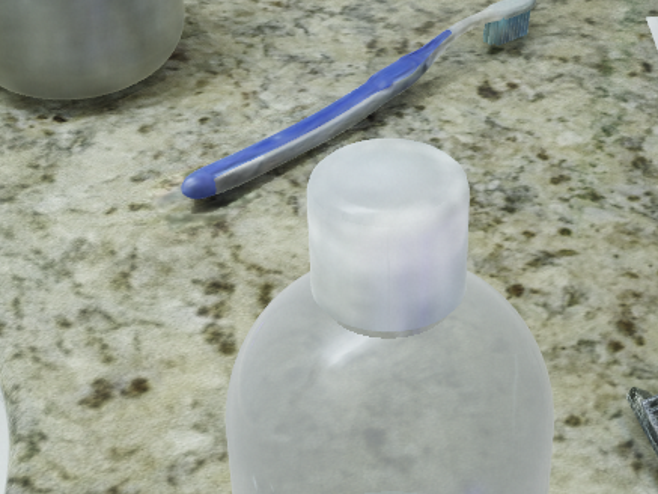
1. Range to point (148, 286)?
18.9 inches
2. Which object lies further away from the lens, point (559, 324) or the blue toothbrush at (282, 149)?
the blue toothbrush at (282, 149)
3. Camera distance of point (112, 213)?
20.3 inches
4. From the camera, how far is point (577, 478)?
15.8 inches
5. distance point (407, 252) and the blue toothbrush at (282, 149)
12.1 inches
